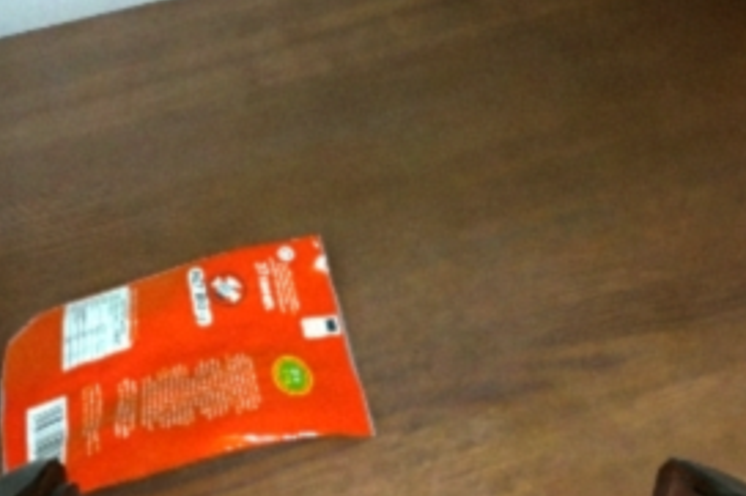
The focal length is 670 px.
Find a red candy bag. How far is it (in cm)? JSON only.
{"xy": [220, 341], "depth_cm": 31.4}
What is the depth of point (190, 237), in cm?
38.0
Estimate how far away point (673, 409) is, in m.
0.296
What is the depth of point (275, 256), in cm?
34.0
